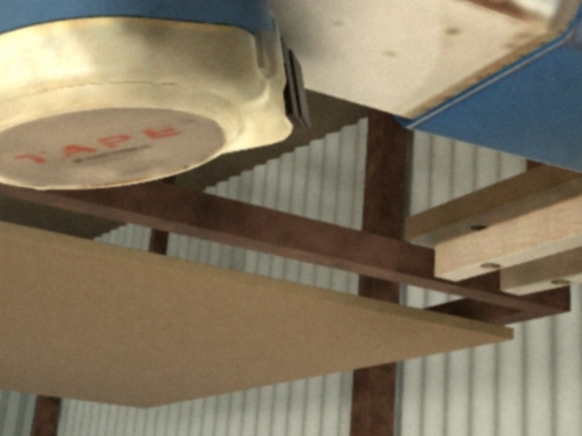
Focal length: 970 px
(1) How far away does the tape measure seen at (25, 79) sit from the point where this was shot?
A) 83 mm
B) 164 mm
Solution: B) 164 mm
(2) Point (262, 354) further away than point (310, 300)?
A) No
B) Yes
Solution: B) Yes
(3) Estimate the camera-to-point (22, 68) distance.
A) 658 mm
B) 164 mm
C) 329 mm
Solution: B) 164 mm
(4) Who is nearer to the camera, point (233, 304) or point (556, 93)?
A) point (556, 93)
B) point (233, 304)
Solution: A) point (556, 93)
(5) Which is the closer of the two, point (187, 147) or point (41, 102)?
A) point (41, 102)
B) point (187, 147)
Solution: A) point (41, 102)
